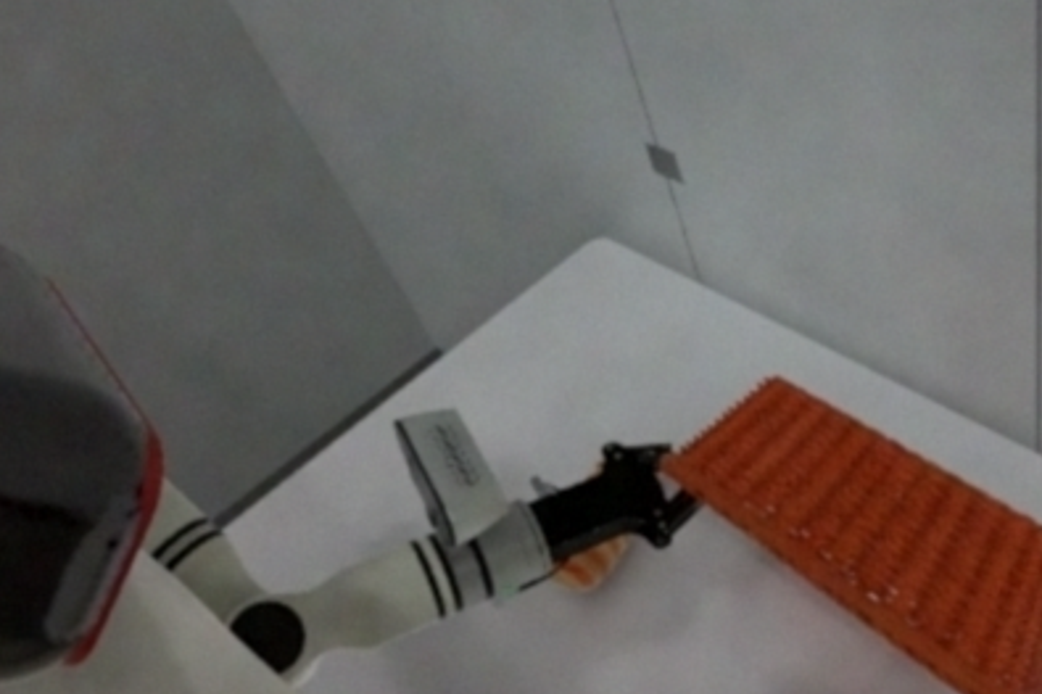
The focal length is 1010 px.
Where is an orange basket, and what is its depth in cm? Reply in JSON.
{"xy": [879, 523], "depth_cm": 60.2}
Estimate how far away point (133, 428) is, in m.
0.231
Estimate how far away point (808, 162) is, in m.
0.791
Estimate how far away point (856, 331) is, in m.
0.903
